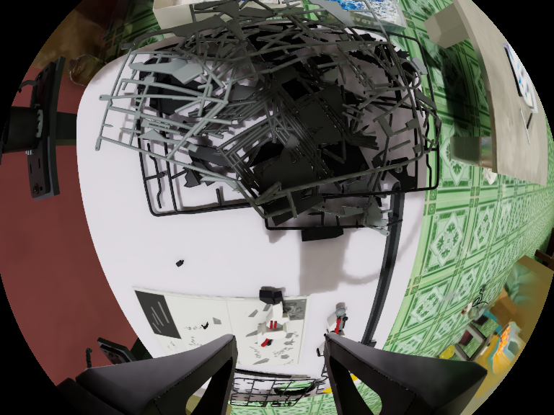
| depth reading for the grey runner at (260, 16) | 0.092 m. |
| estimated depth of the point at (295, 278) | 0.186 m. |
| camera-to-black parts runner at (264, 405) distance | 0.260 m. |
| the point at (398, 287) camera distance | 0.203 m. |
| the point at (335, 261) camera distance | 0.184 m. |
